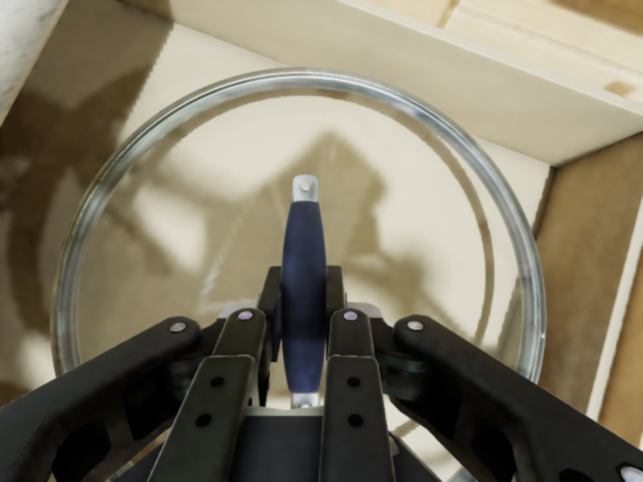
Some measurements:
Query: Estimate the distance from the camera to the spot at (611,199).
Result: 21 cm
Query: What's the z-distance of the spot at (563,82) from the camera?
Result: 19 cm
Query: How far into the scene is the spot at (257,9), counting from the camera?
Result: 23 cm
